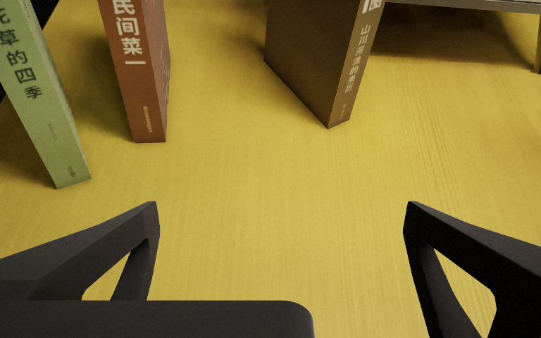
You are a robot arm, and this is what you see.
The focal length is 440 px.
Query: How do I reposition the tool tip sideways and up or down so it's aimed at the spot at pixel [287, 227], in mm?
Result: right 16 mm, then down 222 mm
Query: How far ahead of the fingertips, in the direction they point, is the green book at [63, 147], in mm?
Result: about 304 mm
Query: Left or right: which way must the jaws travel to line up with the brown book at [139, 74]?
Result: left
Query: Relative to the gripper, is the green book at [63, 147] on the left?
Result: yep
Query: In a straight line, how far is the spot at pixel [129, 161] from the fingertips, in mm?
Result: about 445 mm
